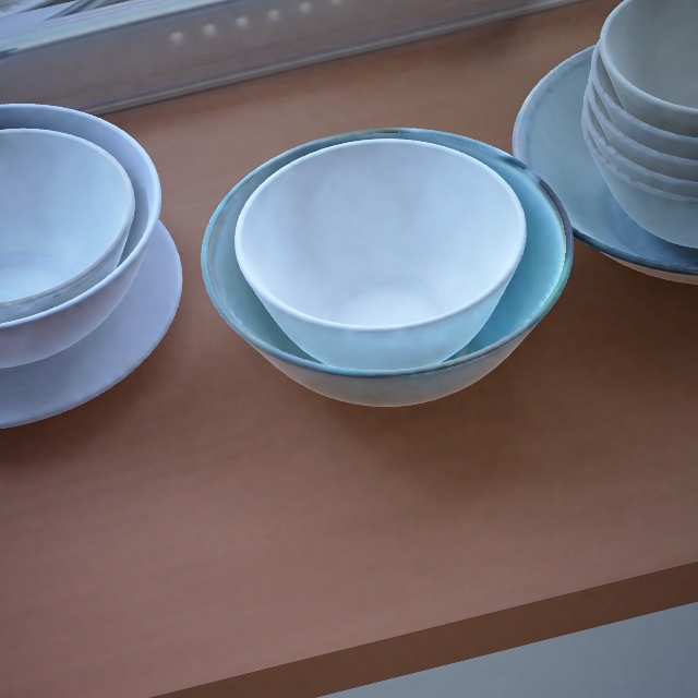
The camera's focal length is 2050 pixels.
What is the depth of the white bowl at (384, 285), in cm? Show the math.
Real span ≈ 11.5 cm
Opposite edges: (235, 254), (523, 254)
Span in pixels = 523 − 235 = 288 px
Depth = focal length × real span ÷ span in pixels = 2050 × 11.5 ÷ 288 = 81.9 cm
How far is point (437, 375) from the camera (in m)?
0.781
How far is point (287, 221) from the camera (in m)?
0.863
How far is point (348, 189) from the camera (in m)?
0.874
